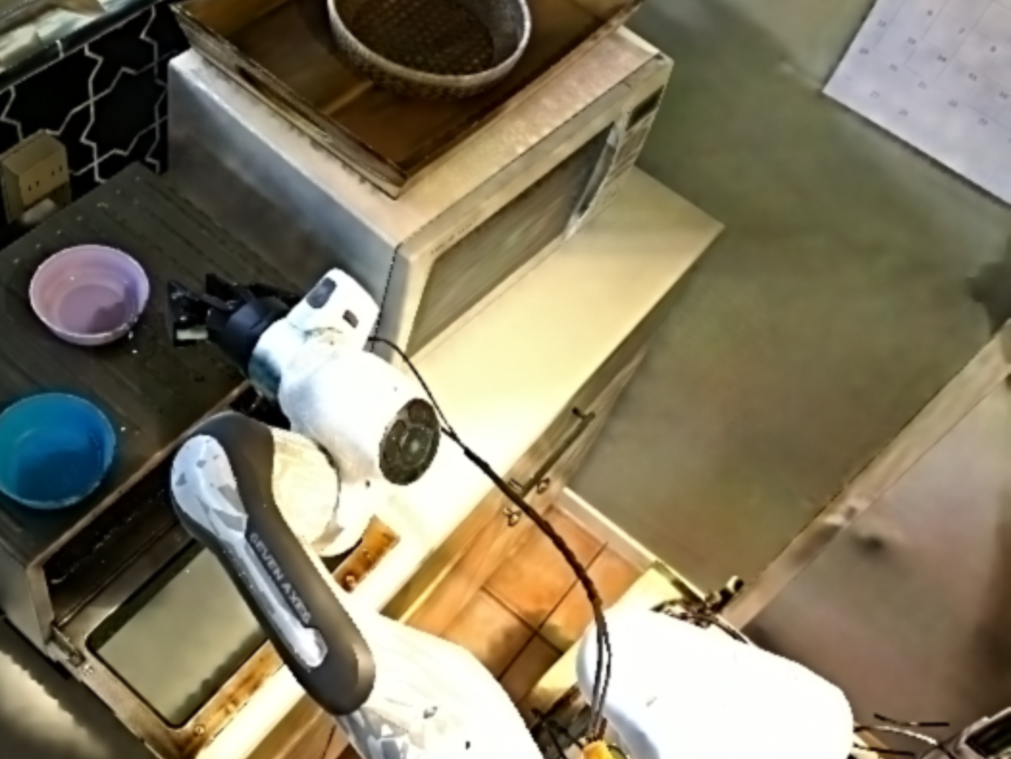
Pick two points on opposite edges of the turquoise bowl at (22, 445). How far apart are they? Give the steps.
Physical span ~ 10.9 cm
Opposite edges: (15, 499), (82, 398)
Span in the image = sqrt((82 - 15)**2 + (499 - 398)**2) = 121 px
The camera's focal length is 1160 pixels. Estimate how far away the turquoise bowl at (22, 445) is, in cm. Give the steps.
Depth = focal length * physical span / span in the image = 1160 * 10.9 / 121 = 104.5 cm
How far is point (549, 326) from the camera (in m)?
1.607
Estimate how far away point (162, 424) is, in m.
1.134
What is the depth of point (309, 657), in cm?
80.4
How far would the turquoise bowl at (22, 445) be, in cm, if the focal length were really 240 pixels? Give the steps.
Depth = focal length * physical span / span in the image = 240 * 10.9 / 121 = 21.6 cm
